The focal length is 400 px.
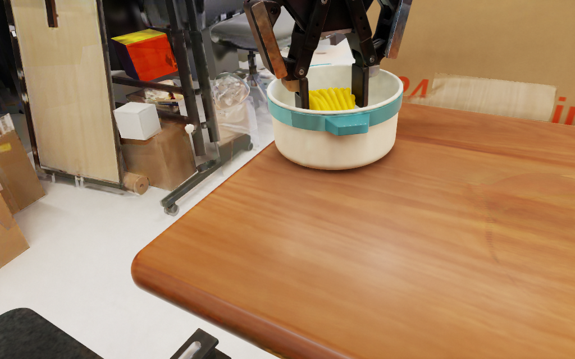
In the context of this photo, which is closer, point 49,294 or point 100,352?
point 100,352

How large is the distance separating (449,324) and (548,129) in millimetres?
278

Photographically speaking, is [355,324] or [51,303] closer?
[355,324]

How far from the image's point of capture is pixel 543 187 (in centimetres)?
32.0

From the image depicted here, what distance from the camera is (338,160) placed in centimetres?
35.1

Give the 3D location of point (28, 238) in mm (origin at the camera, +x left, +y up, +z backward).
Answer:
(980, -222, -1530)

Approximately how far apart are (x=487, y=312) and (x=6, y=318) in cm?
33.2

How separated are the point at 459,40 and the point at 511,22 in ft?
0.174

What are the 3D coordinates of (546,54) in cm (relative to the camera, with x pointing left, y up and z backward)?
(-27.0, 13.1, -42.2)

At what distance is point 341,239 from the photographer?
0.938 feet

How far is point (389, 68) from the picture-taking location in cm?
50.6

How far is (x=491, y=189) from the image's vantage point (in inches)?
12.73

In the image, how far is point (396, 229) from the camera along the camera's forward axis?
290 mm

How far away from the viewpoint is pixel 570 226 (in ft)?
0.921

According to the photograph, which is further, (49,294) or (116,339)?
(49,294)

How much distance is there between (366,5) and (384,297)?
0.751ft

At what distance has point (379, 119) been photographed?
0.337 metres
